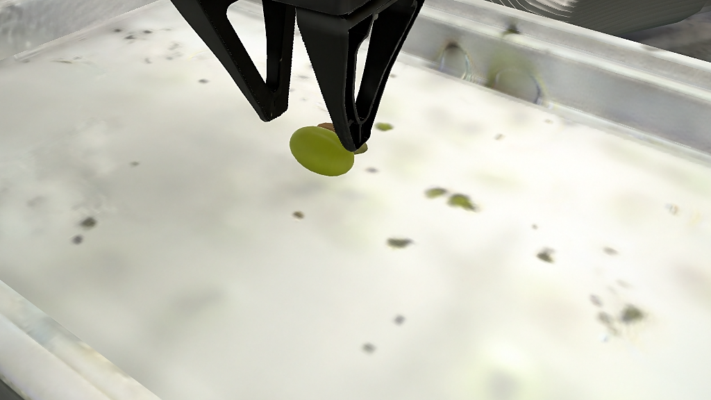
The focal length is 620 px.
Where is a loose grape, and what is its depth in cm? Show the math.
Position in the image: (336, 160)
Edges: (298, 129), (343, 174)
Span in the image = sqrt((343 - 298)^2 + (174 - 129)^2) = 64 px
Real span: about 2.9 cm
Depth = focal length * real span / span in the image = 620 * 2.9 / 64 = 28.1 cm
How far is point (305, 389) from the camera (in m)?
0.19
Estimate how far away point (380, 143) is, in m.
0.30
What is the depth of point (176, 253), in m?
0.24
